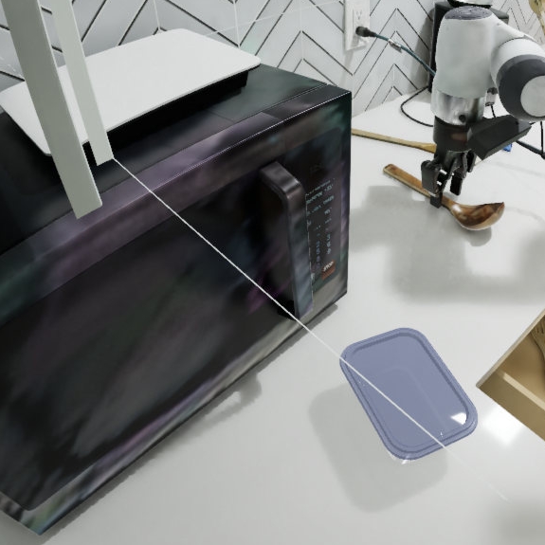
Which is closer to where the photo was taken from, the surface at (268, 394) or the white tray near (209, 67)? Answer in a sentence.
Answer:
Out of the surface at (268, 394) and the white tray near (209, 67), closest to the camera is the white tray near (209, 67).
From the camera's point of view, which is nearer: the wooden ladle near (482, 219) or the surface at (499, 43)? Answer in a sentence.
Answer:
In the depth comparison of the wooden ladle near (482, 219) and the surface at (499, 43), the closer one is the surface at (499, 43).
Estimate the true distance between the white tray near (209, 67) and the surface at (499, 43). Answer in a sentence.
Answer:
Going straight from the white tray near (209, 67) to the surface at (499, 43) covers 0.435 m.
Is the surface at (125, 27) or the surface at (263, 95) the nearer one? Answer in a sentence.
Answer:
In the depth comparison of the surface at (125, 27) and the surface at (263, 95), the closer one is the surface at (263, 95).
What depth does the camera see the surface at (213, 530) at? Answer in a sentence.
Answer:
The surface at (213, 530) appears at a camera distance of 0.490 m.
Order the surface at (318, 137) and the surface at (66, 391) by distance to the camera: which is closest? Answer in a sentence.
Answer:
Of the surface at (318, 137) and the surface at (66, 391), the shallower in depth is the surface at (66, 391).
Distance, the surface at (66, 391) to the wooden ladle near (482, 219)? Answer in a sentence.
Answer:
The straight-line distance between the surface at (66, 391) and the wooden ladle near (482, 219) is 0.720 m.
